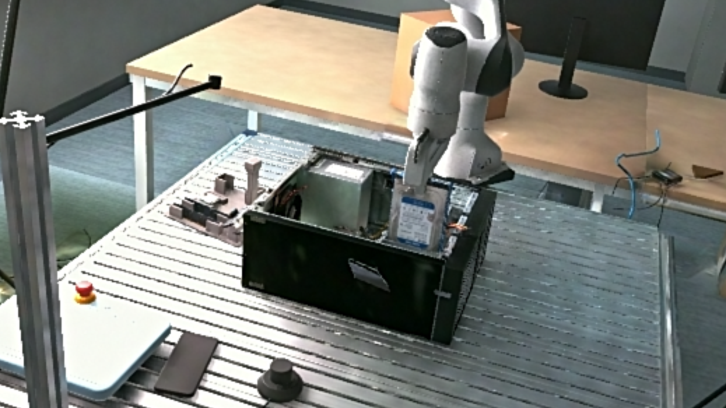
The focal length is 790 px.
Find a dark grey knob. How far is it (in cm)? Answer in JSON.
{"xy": [279, 377], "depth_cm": 130.1}
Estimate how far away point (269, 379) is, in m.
1.32
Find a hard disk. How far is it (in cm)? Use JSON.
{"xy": [414, 218], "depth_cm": 147.3}
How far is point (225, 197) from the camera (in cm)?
186.7
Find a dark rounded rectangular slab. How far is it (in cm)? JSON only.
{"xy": [188, 366], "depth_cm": 134.1}
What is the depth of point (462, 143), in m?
2.04
